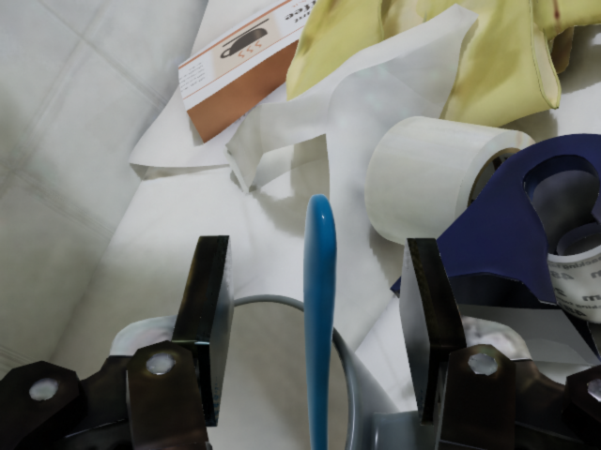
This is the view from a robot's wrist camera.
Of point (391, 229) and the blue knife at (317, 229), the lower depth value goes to the blue knife at (317, 229).
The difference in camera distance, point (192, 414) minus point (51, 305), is -36.4cm.
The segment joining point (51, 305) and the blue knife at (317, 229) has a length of 35.8cm.
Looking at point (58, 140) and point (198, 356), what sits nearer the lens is point (198, 356).
